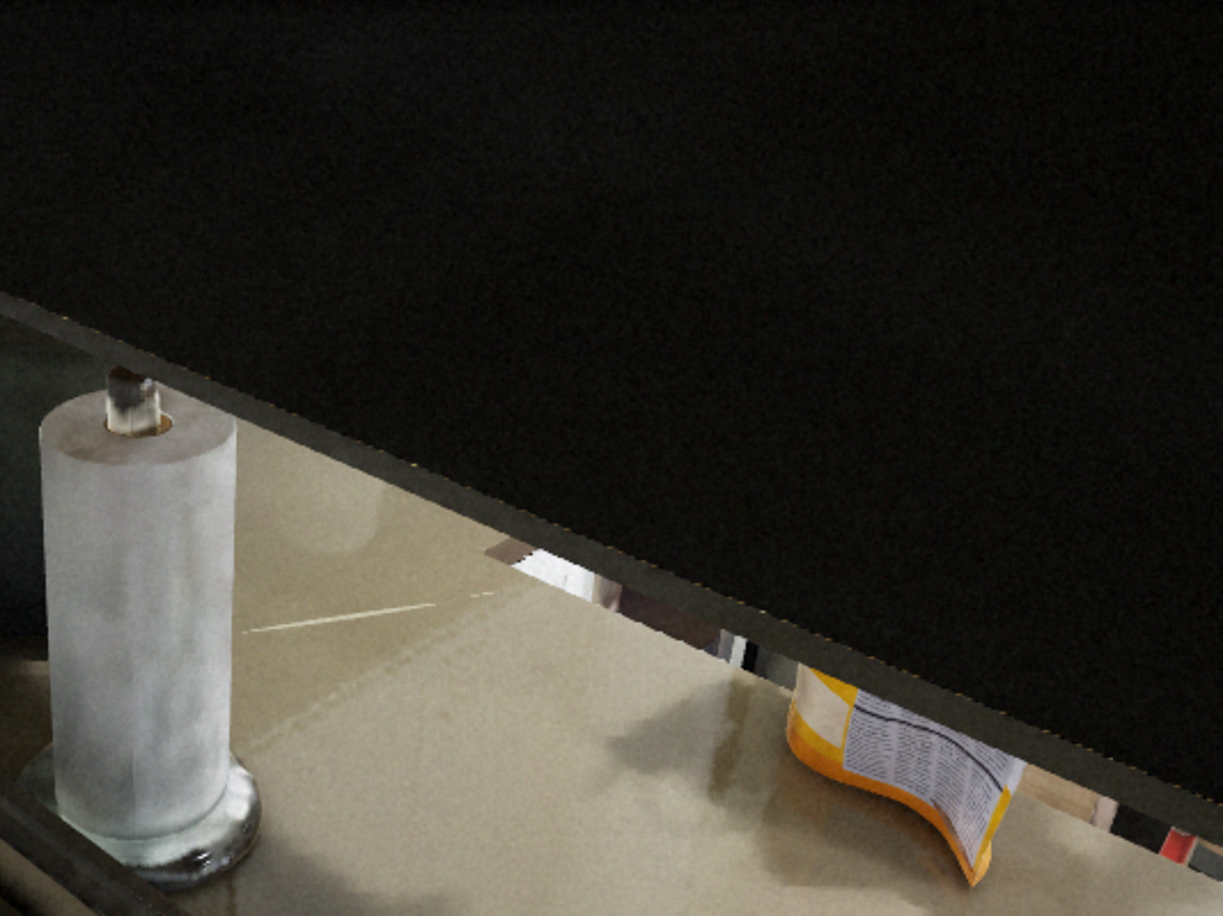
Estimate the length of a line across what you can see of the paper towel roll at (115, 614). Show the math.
Physical span ≈ 11.8 cm
Opposite edges: (48, 614), (231, 614)
Span in pixels = 231 - 48 = 183 px
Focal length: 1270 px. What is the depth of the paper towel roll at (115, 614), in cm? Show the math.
Depth = focal length × physical span / span in pixels = 1270 × 11.8 / 183 = 81.9 cm
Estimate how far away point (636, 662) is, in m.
1.185
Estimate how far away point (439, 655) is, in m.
1.163
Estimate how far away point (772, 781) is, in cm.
104.0
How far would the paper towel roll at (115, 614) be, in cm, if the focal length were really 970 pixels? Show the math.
Depth = focal length × physical span / span in pixels = 970 × 11.8 / 183 = 62.5 cm
